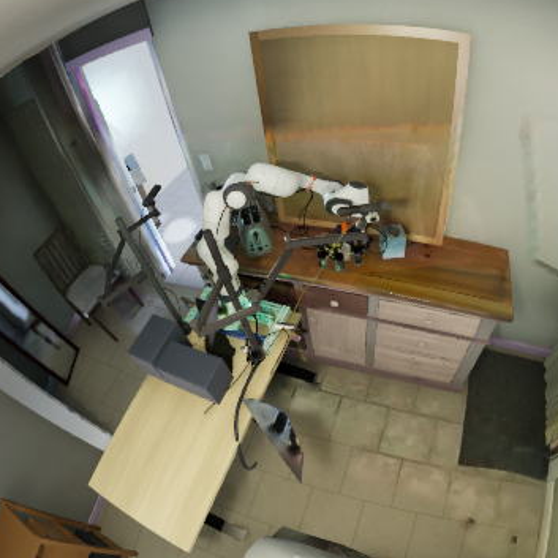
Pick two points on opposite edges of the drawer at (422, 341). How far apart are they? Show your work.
Real size ~ 51.5 cm
Opposite edges: (376, 332), (466, 351)
Size in the image = sqrt((466 - 376)**2 + (351 - 332)**2) = 92 px
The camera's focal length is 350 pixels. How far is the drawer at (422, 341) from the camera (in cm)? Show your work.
Distance from the camera = focal length * real size / size in the image = 350 * 51.5 / 92 = 195.9 cm
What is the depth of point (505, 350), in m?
2.339
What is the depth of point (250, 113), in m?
1.515
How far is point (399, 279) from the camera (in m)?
1.623
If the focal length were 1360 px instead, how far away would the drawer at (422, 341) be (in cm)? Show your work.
Distance from the camera = focal length * real size / size in the image = 1360 * 51.5 / 92 = 761.3 cm
